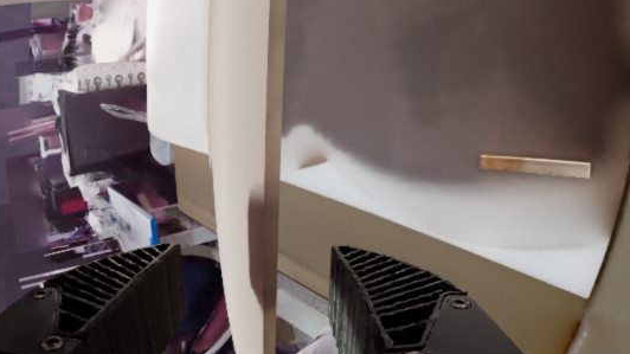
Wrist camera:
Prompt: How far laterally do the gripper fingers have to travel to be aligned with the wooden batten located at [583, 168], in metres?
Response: right: 0.374 metres

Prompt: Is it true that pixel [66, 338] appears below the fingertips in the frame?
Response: yes

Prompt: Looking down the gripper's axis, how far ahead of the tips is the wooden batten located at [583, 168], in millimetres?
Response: 247 millimetres

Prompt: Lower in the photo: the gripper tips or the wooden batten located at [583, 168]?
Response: the gripper tips

